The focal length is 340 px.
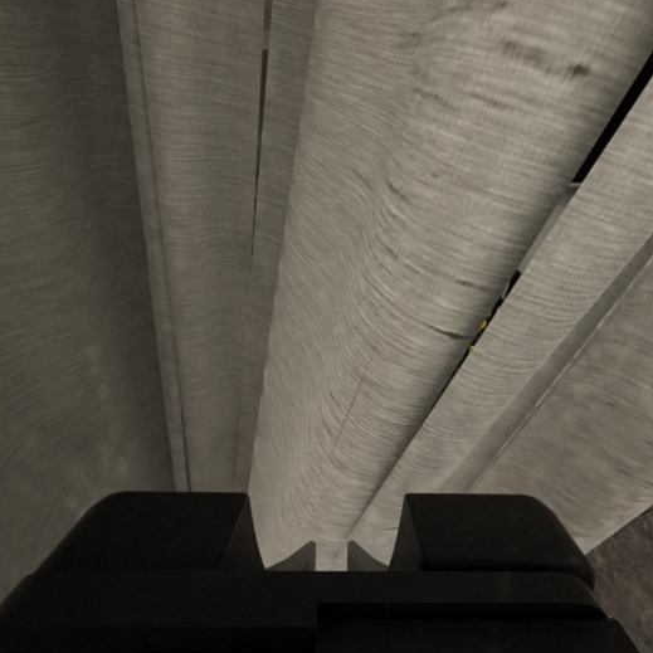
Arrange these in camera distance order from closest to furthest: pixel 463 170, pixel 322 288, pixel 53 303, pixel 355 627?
pixel 355 627
pixel 463 170
pixel 322 288
pixel 53 303

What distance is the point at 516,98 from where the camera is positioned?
7.6 centimetres

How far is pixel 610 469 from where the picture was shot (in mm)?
181

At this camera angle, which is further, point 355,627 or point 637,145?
point 637,145

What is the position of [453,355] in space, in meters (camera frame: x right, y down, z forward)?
(0.047, 0.010, 0.121)

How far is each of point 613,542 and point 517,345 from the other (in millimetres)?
1662

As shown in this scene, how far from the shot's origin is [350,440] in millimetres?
161

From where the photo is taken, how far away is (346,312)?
0.150 metres

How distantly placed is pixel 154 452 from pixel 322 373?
58.4cm

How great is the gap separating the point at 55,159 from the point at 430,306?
11.94 inches

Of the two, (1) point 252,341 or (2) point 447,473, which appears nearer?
(2) point 447,473

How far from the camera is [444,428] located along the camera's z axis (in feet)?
0.437

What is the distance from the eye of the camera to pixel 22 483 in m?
0.340

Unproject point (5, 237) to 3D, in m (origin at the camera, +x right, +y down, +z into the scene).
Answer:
(-0.220, -0.063, 0.254)

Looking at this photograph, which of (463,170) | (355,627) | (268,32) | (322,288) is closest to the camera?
(355,627)

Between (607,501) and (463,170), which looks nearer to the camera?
(463,170)

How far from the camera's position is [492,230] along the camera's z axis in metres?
0.092

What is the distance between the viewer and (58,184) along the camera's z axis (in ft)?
0.894

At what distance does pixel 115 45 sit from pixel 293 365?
310mm

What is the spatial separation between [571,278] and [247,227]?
0.286 metres

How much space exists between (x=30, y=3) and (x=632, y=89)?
1.518 metres

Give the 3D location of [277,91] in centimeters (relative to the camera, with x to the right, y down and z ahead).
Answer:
(-3.5, -17.5, 25.3)

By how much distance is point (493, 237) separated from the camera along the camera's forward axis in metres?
0.093
